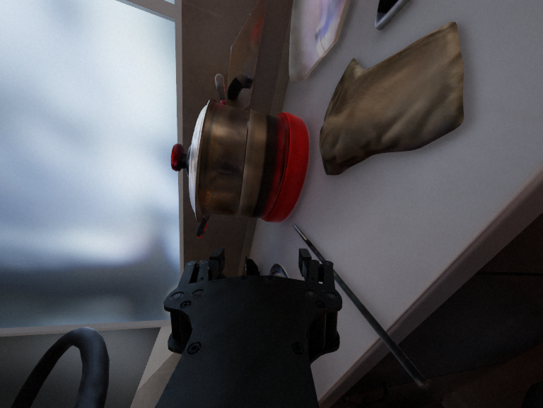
- The spot at pixel column 229, row 122 and the spot at pixel column 442, row 110: which one is nearer to the camera?
(1) the spot at pixel column 442, row 110
(2) the spot at pixel column 229, row 122
- 1
- The brownish cloth at column 407, row 94 and the spot at pixel column 307, row 358: which one is nearer to the camera?
(1) the spot at pixel column 307, row 358
(2) the brownish cloth at column 407, row 94
- 1
- The black chopstick at column 391, row 346 and the spot at pixel column 211, row 211: which one is nearer to the camera?
(1) the black chopstick at column 391, row 346
(2) the spot at pixel column 211, row 211
- 1
- The spot at pixel column 211, row 277 and the spot at pixel column 223, row 161: which one is nearer to the camera?
(1) the spot at pixel column 211, row 277
(2) the spot at pixel column 223, row 161
- 1
